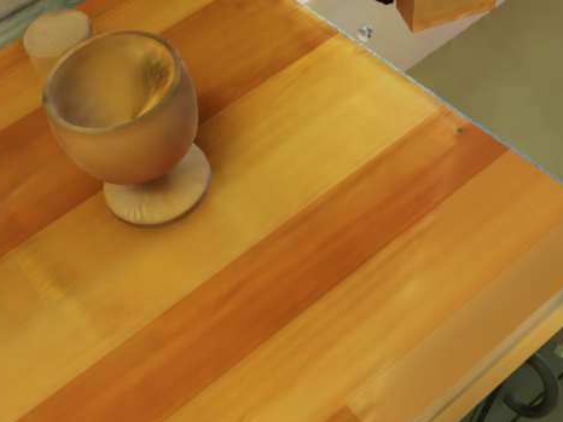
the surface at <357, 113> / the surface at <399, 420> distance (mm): 117
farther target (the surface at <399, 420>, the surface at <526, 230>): surface at <526, 230>
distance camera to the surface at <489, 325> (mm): 199
